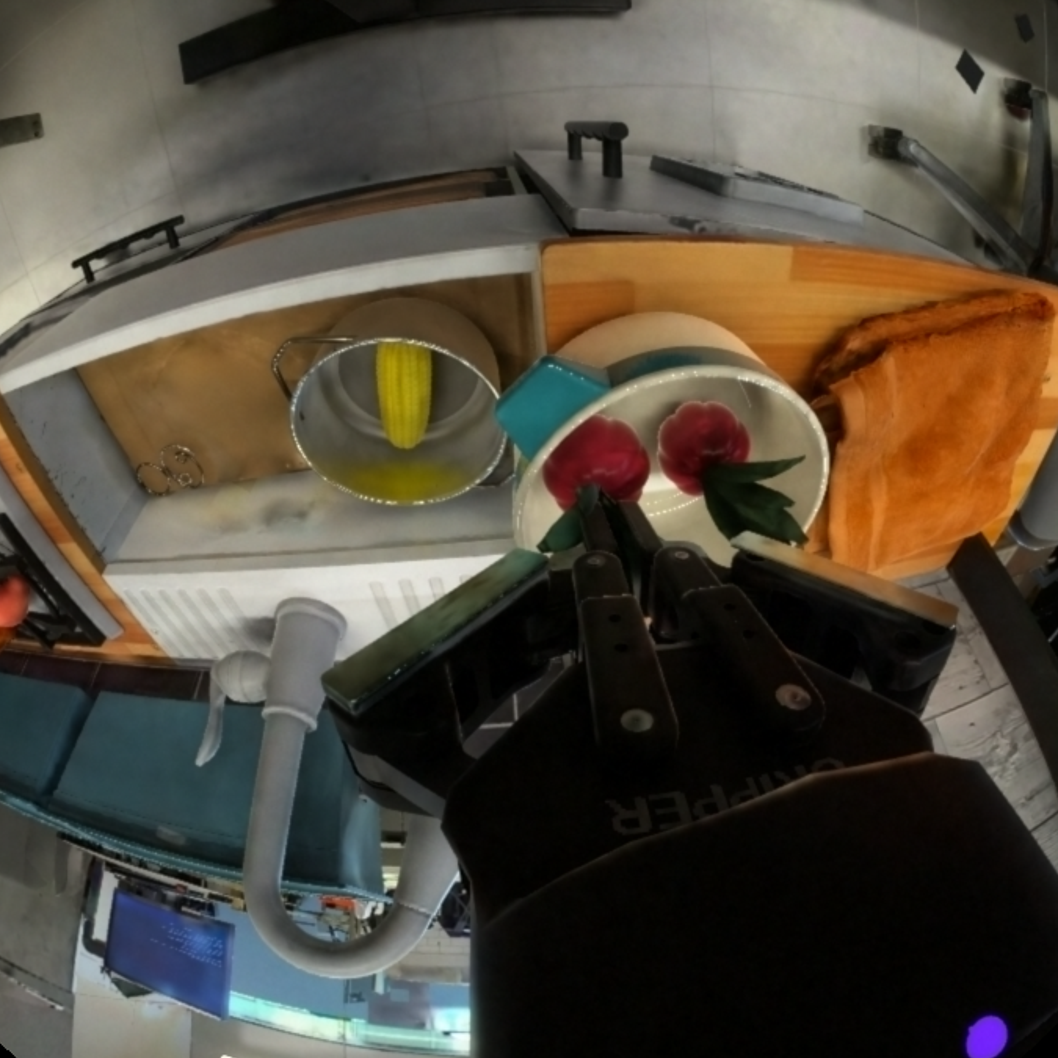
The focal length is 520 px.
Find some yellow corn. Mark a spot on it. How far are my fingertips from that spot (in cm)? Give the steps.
Where the fingertips would meet: at (607, 526), depth ≈ 16.9 cm
Yellow corn: at (403, 381), depth ≈ 28.1 cm
Forward = object depth - fingertip depth = 28.1 - 16.9 = 11.2 cm
Right of the fingertips ≈ -9.4 cm
Down from the fingertips ≈ -7.4 cm
Straight-line distance = √(forward² + right² + down²) = √(11.2² + (-9.4)² + (-7.4)²) = 16.4 cm
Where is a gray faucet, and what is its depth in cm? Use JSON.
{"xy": [297, 629], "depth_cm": 29.1}
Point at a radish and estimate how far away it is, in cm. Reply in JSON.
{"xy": [687, 441], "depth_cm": 19.9}
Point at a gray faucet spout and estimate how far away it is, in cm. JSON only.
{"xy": [271, 806], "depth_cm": 21.4}
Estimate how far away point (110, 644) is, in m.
0.349
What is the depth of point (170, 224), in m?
0.472
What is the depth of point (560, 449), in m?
0.185
